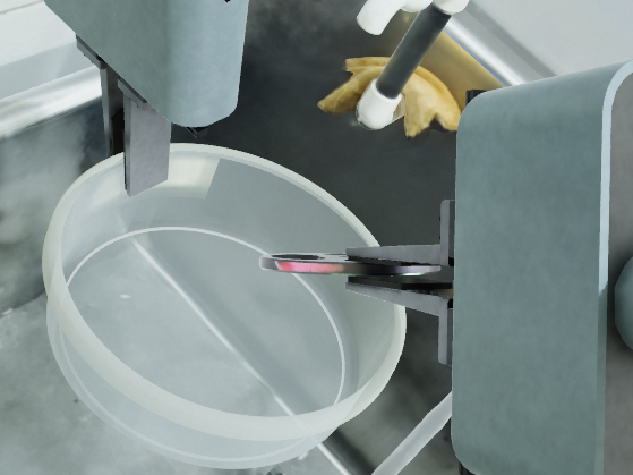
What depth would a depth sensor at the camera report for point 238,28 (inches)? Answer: 18.0
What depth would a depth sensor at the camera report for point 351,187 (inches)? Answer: 35.6
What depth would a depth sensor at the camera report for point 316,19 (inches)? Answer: 33.6
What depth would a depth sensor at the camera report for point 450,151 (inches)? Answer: 32.1
